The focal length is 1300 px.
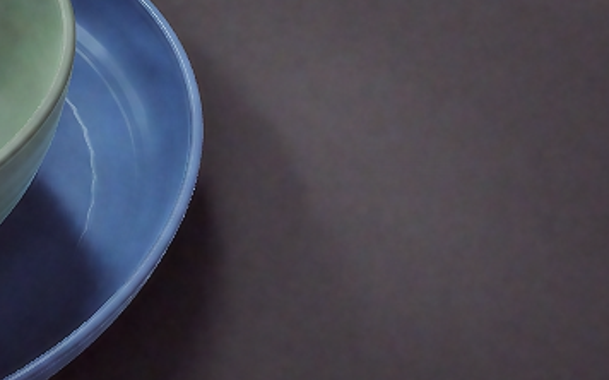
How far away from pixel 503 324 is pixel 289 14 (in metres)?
0.131

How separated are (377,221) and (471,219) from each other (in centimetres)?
2.6

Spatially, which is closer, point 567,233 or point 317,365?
point 317,365

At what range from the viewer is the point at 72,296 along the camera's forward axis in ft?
1.028

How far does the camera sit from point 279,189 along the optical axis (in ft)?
1.166

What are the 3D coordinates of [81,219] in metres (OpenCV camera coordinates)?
(-0.057, 0.008, 0.333)

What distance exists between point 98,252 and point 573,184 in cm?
13.6

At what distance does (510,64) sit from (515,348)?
111 millimetres

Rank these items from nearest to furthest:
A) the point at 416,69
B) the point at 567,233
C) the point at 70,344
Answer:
1. the point at 70,344
2. the point at 567,233
3. the point at 416,69

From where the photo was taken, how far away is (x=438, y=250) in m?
0.345

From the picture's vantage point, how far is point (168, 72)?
0.350 metres

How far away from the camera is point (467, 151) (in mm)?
373

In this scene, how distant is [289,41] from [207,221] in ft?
0.262

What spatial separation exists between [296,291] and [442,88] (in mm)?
94

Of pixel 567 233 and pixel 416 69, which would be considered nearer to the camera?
pixel 567 233

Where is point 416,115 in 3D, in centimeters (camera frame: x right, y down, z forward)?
(3.3, -2.2, 38.2)

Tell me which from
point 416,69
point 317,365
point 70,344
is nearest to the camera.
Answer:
point 70,344

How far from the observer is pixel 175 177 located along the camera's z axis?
32.7 centimetres

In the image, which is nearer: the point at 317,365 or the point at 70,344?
the point at 70,344

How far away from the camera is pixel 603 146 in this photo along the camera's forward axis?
38.1 cm

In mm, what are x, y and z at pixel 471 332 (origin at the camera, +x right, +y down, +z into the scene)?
(42, 36, 327)

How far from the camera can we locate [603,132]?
38.5 cm

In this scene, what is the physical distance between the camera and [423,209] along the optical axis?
355 mm
